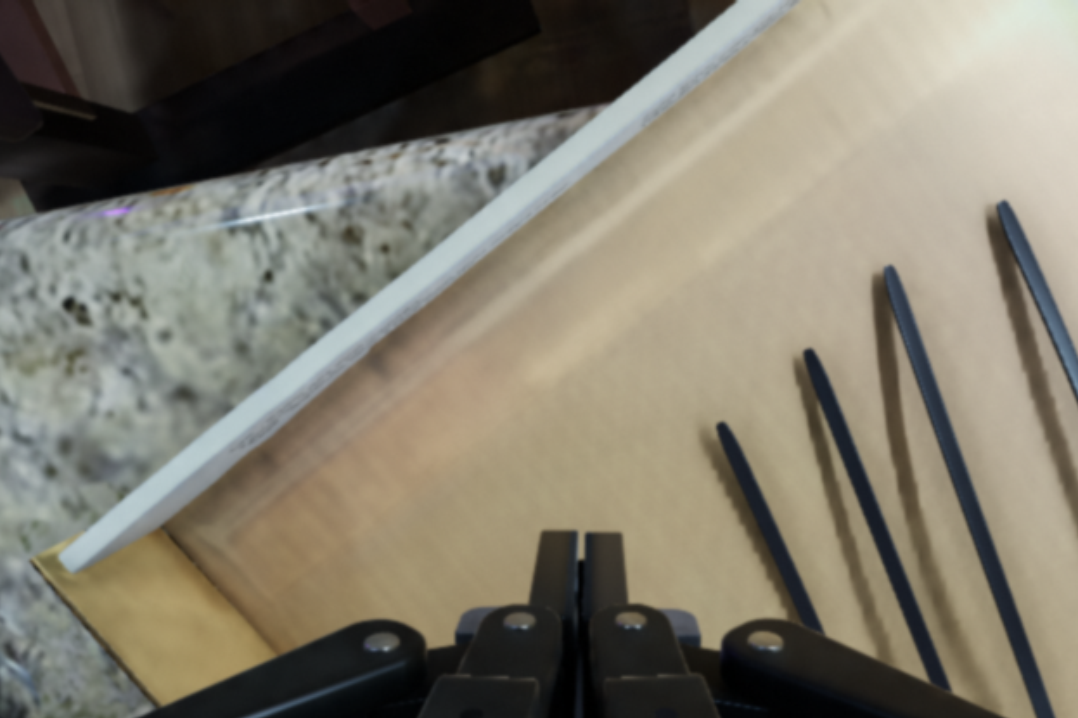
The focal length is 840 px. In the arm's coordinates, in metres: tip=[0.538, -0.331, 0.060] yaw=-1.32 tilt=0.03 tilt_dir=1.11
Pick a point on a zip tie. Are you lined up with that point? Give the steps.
Zip tie: pixel (772, 532)
Where the gripper would land: (592, 477)
Gap right in the image ≈ 0.051 m
Gap up in the image ≈ -0.014 m
Image right, in the arm's axes = (cos(yaw), sin(yaw)) = (cos(-1.32), sin(-1.32)) = (0.248, -0.969)
Image up, in the arm's axes = (-sin(yaw), cos(yaw)) = (0.969, 0.248)
Move = gap right × image right + gap up × image up = 0.051 × (0.248, -0.969) + (-0.014) × (0.969, 0.248) = (-0.001, -0.053) m
Goal = tip + move = (0.538, -0.331) + (-0.001, -0.053) = (0.537, -0.384) m
Length of the move = √((-0.001)² + (-0.053)²) = 0.053 m
Lined up (within 0.02 m)? 0.053 ≥ 0.02, so no
